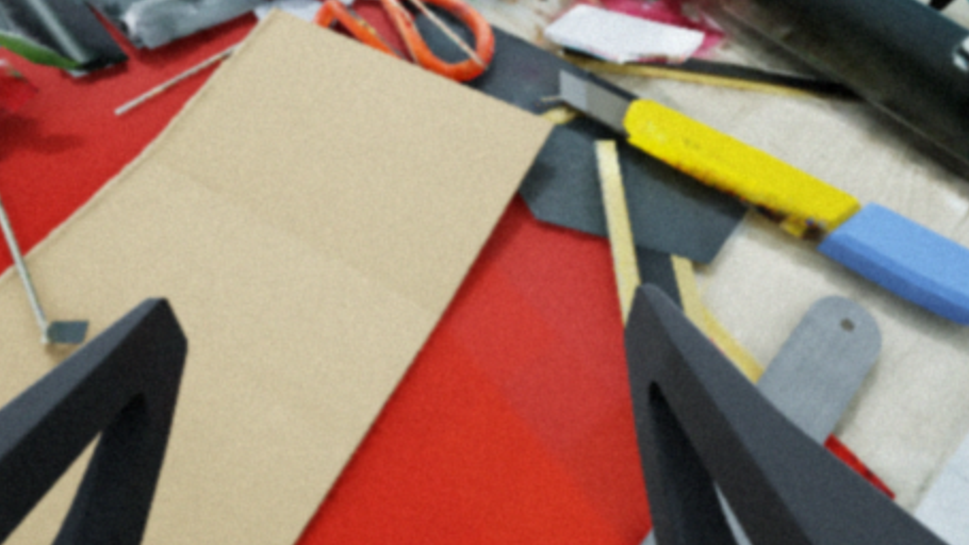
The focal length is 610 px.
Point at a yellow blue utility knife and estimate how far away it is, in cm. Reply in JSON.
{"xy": [887, 245], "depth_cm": 24.4}
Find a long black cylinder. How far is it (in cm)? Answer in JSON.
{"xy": [884, 39], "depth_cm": 28.6}
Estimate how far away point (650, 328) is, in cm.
9.3
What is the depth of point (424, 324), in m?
0.238
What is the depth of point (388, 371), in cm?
22.7
